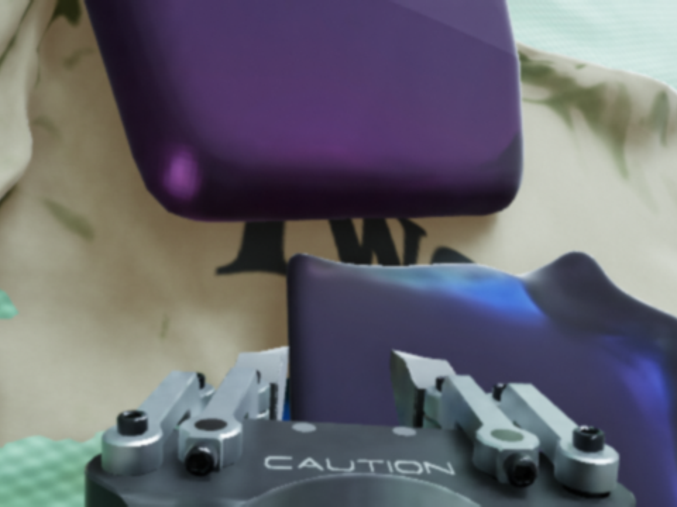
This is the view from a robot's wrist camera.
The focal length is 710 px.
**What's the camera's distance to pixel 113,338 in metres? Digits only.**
0.261

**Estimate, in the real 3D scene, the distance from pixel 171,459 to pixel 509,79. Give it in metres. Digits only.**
0.294

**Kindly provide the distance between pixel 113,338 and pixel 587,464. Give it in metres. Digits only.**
0.190

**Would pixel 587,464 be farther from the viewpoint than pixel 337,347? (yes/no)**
No.

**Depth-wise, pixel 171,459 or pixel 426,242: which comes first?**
pixel 171,459

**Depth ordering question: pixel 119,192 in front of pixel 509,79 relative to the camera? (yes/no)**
Yes.

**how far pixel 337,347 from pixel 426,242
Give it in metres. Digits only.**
0.105

